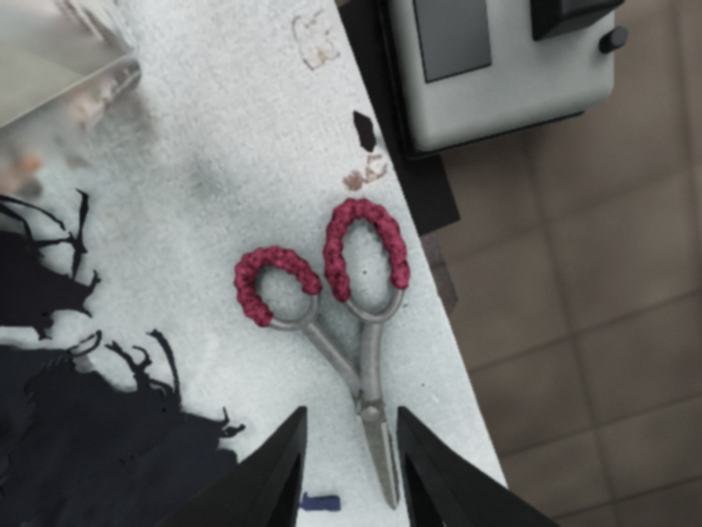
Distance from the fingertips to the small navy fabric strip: 5.4 inches.
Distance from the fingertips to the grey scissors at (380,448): 3.4 inches.
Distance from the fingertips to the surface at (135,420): 5.6 inches.
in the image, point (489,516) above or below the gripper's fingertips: Below.
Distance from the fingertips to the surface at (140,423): 5.5 inches.
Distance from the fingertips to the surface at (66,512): 6.6 inches.
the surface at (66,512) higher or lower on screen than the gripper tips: Lower.
